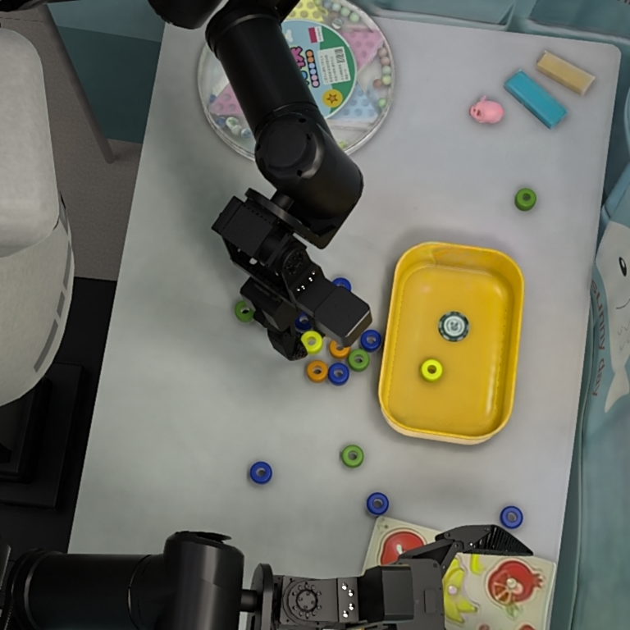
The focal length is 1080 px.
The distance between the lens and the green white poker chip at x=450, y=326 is 1.41 m.
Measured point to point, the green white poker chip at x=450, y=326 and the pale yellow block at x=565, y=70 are 0.41 m apart.
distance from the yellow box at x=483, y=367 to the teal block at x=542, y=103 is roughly 0.39 m
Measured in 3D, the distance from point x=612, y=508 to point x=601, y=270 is 0.29 m.
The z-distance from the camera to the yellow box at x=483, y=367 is 1.39 m.
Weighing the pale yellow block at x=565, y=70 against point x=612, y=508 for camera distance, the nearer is point x=612, y=508.
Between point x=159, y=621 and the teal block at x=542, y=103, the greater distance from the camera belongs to the teal block at x=542, y=103.
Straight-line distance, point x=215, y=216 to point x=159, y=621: 0.64 m.
